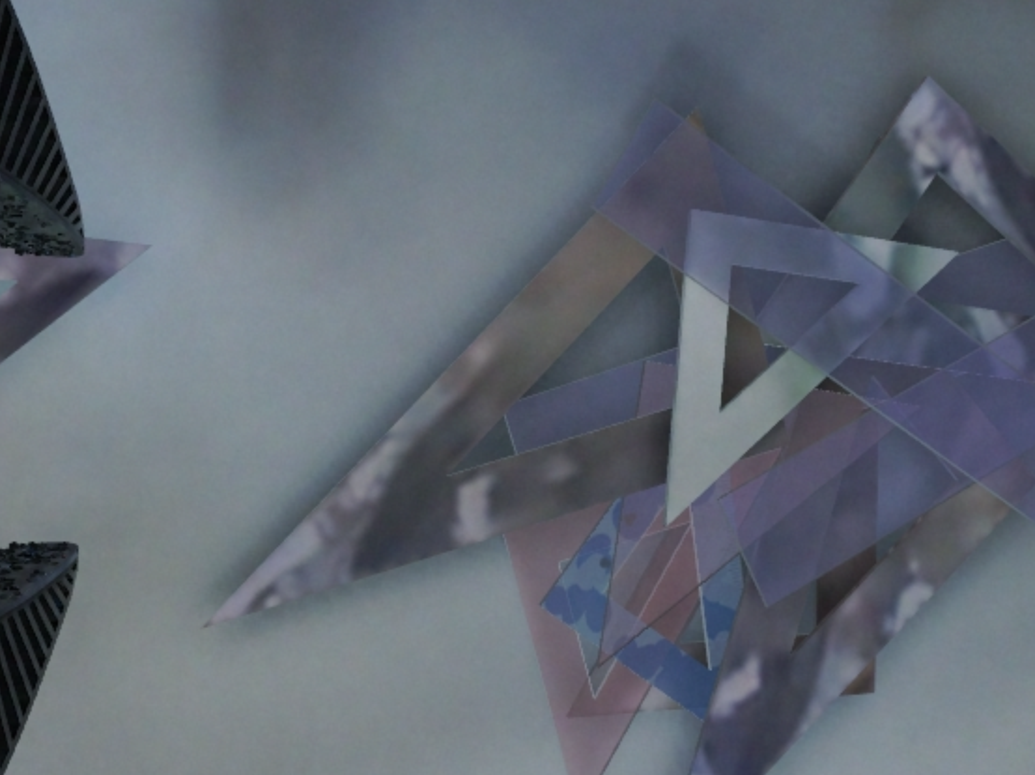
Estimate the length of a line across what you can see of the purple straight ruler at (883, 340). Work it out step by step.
True span ≈ 2.9 cm
Edge pixels: (848, 390), (917, 293)
Span in the image = √((917 − 848)² + (390 − 293)²) = 119 px
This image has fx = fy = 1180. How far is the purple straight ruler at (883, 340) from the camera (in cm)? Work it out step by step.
Depth = focal length × true span ÷ span in the image = 1180 × 2.9 ÷ 119 = 28.8 cm
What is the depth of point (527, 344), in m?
0.256
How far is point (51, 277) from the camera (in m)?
0.243
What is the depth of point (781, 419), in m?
0.265
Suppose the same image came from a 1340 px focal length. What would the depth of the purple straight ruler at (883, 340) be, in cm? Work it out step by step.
Depth = focal length × true span ÷ span in the image = 1340 × 2.9 ÷ 119 = 32.7 cm
